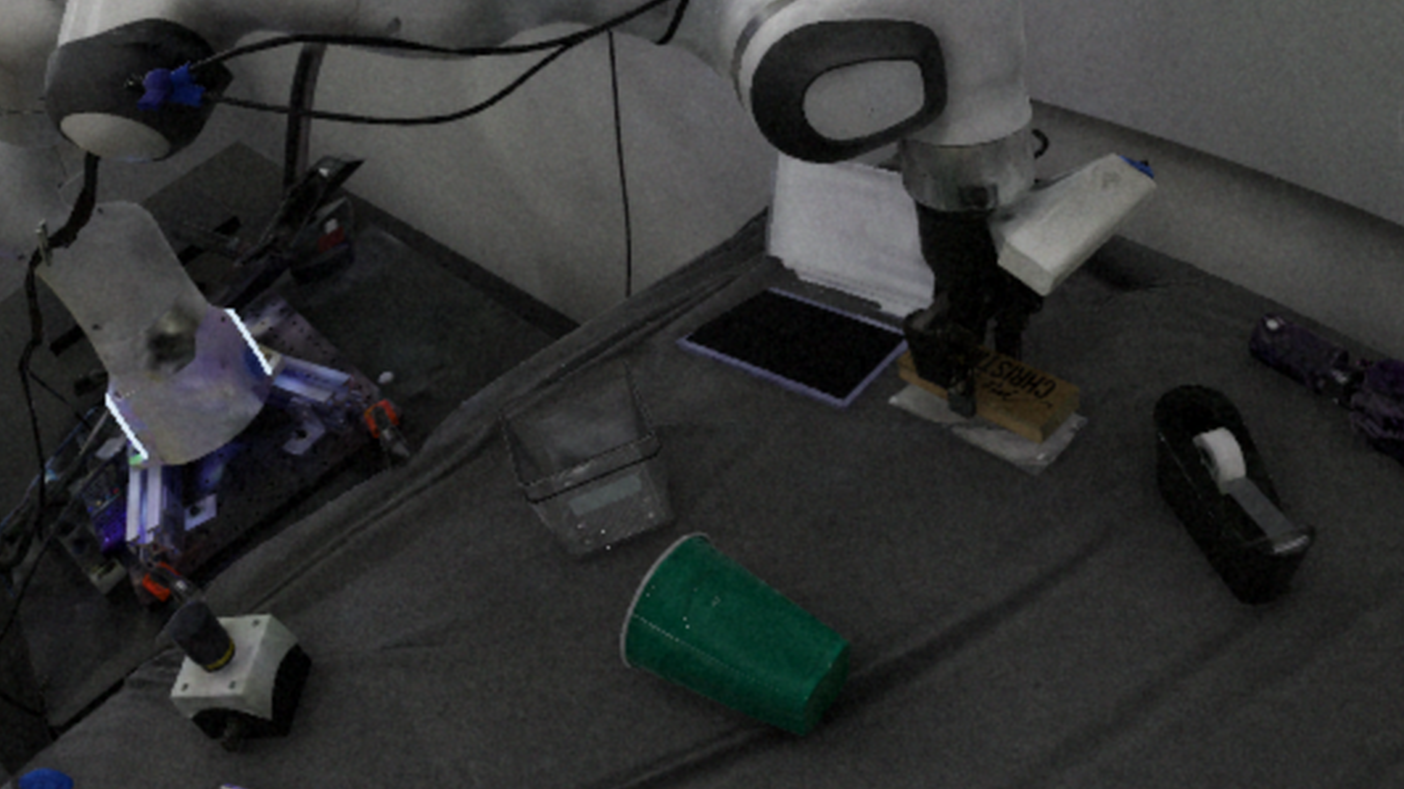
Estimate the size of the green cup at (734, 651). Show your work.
Physical span: about 13.8 cm
Edges: (641, 581), (822, 717)
Span in pixels = sqrt((822 - 641)^2 + (717 - 581)^2) = 226 px
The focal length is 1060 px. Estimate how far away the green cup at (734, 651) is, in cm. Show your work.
Distance from the camera = focal length * physical span / span in pixels = 1060 * 13.8 / 226 = 64.7 cm
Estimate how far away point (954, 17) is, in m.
0.52
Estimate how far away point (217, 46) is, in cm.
50.2
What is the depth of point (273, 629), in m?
0.75
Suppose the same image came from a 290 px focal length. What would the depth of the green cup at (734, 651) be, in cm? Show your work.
Distance from the camera = focal length * physical span / span in pixels = 290 * 13.8 / 226 = 17.7 cm
